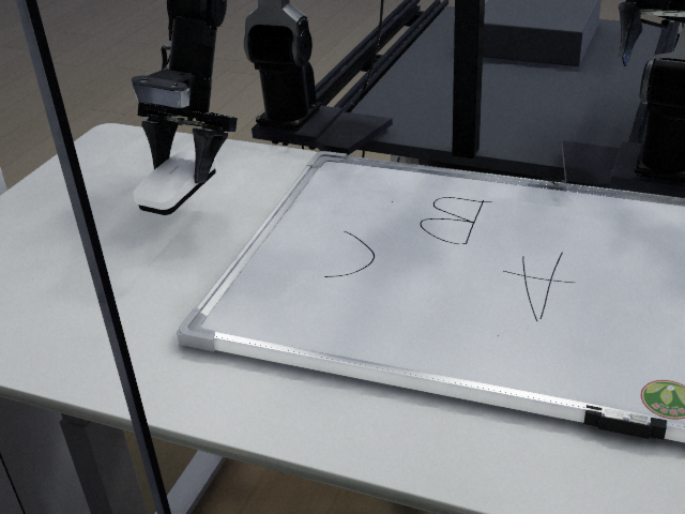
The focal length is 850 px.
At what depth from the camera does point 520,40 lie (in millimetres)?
1641

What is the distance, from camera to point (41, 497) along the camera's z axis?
1.517 m

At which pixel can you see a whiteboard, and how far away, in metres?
[300, 288], 1.019 metres

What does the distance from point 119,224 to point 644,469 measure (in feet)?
2.480

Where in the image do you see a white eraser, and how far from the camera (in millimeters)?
[176,180], 1129 millimeters

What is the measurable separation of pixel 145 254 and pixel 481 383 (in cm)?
49.4

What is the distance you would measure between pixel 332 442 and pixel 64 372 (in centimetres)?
31.9

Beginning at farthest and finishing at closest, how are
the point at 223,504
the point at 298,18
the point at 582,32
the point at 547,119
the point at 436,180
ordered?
the point at 223,504, the point at 582,32, the point at 547,119, the point at 298,18, the point at 436,180

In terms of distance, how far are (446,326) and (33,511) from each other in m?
0.936

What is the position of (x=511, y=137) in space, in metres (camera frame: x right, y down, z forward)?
(0.279, -0.197, 1.403)

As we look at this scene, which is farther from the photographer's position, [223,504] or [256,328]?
[223,504]

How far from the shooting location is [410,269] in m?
1.038

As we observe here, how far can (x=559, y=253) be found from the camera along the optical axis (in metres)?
1.048

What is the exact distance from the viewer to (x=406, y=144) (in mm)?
1405

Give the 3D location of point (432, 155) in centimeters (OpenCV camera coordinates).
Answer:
(14.8, -16.5, 139.1)

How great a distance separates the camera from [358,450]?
0.823 m

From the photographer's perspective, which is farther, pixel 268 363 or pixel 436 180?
pixel 436 180

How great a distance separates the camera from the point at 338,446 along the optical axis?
2.720 feet

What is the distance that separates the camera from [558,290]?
0.986 m
